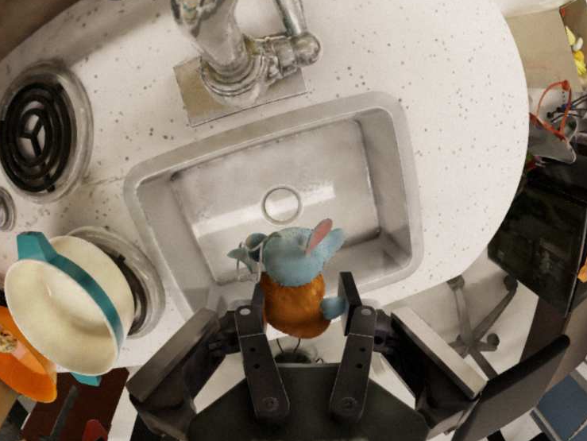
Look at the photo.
Distance from the dark grey bag near <544, 138> to pixel <276, 185>?

744 mm

what depth is the cream pot near <61, 321> at

231 mm

Is the office chair near <538, 367> less than 300 mm out from the lens?

No

Identify whichever of the grey faucet near <213, 32> and the dark grey bag near <544, 138> lies farther from the camera.

The dark grey bag

What's the camera's distance to pixel <193, 176>?

293 mm

Does pixel <264, 152> or pixel <289, 397> sit farther from the camera?

Pixel <264, 152>

